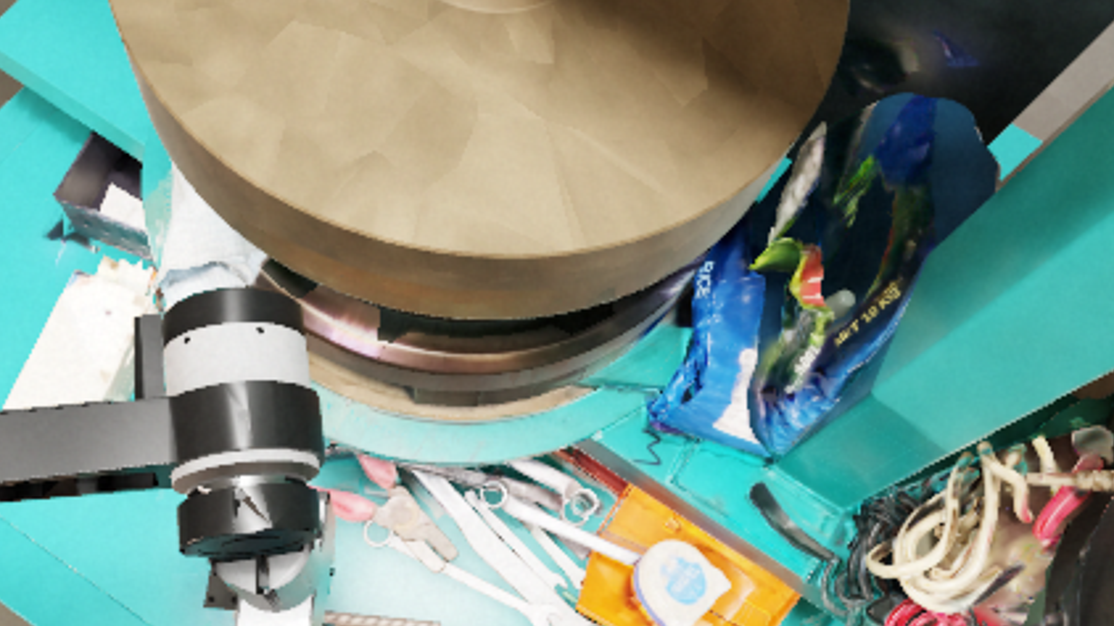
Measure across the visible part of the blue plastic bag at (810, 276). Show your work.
Actual span ≈ 30.8 cm
Edge pixels: (692, 435), (944, 98)
Span in the image = √((944 - 692)² + (435 - 98)²) = 421 px
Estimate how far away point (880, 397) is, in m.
0.606
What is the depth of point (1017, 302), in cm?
47.5
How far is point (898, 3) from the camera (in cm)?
80.1
